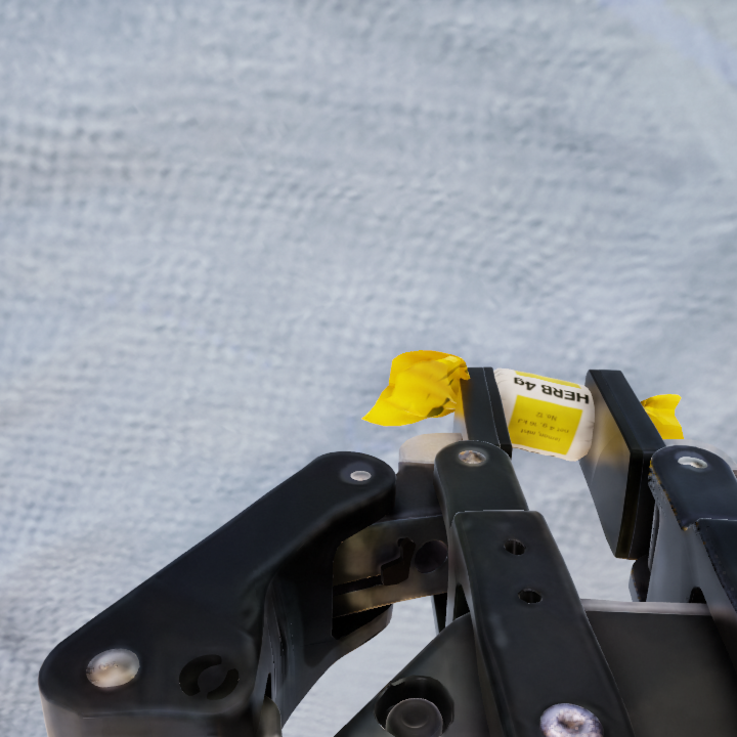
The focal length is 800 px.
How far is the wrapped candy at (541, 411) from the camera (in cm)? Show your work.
True size ≈ 1.6 cm
Opposite edges: (532, 452), (549, 377)
Apparent size = √((549 − 532)² + (452 − 377)²) = 77 px
Distance = focal length × true size ÷ apparent size = 800 × 1.6 ÷ 77 = 16.6 cm
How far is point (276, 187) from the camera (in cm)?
21.0
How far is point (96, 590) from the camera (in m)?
0.26
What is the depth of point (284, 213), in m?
0.21
